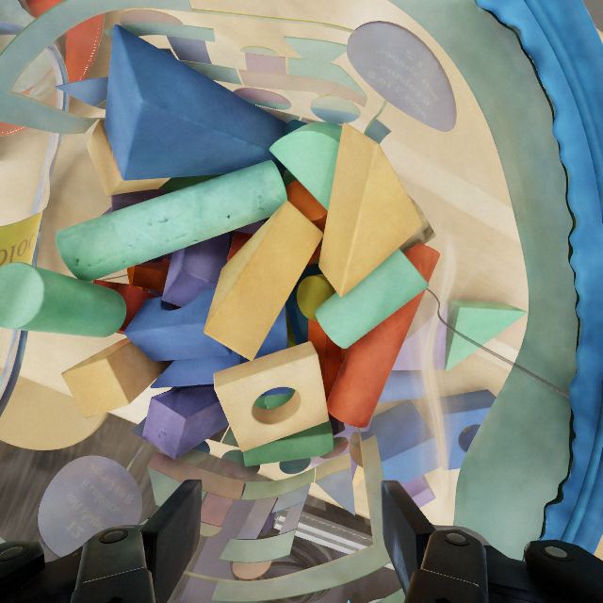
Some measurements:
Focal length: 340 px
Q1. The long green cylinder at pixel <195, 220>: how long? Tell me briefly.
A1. That's around 15.0 centimeters.

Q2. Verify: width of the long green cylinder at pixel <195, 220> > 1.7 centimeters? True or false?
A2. True.

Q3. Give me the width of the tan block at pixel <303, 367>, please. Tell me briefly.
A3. roughly 7.3 centimeters

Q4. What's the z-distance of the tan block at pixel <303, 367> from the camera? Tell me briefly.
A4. The depth is 24.1 centimeters.

